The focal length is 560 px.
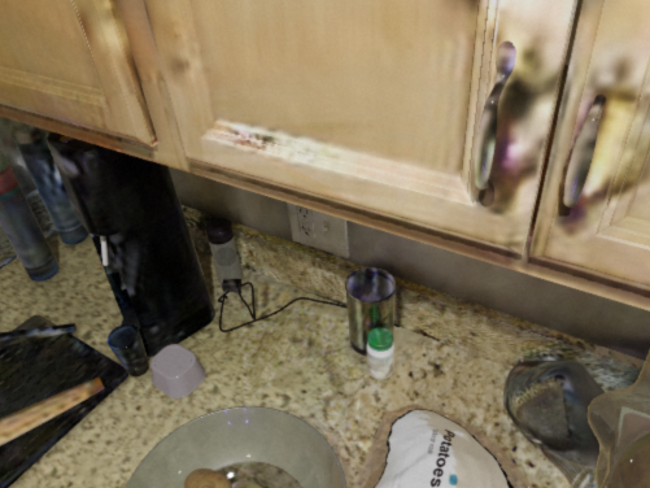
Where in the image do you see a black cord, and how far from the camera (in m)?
[232,286], 1.137 m

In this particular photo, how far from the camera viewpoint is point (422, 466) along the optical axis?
0.74 metres

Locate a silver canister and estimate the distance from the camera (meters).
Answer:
(375,287), 0.998 meters

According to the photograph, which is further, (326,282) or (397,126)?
(326,282)

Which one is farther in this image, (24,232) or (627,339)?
(24,232)

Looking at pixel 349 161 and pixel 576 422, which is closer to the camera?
pixel 349 161

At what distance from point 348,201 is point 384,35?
0.487ft

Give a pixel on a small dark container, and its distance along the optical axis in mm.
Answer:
(129, 353), 953 mm

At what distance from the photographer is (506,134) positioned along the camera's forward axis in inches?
14.86

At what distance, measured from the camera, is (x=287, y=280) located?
115.6cm

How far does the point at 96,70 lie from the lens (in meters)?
0.58

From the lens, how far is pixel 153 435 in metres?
0.91

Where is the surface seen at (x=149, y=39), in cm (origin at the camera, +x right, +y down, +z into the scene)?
(-16.6, -19.4, 53.2)

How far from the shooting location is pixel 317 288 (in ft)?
3.67

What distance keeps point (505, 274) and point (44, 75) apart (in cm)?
68.8

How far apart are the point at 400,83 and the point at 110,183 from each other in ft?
1.82

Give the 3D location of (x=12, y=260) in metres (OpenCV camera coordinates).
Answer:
(-0.717, 0.037, 1.286)

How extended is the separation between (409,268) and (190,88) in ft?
1.86

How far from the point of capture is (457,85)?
386 millimetres

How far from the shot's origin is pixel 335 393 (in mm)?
945
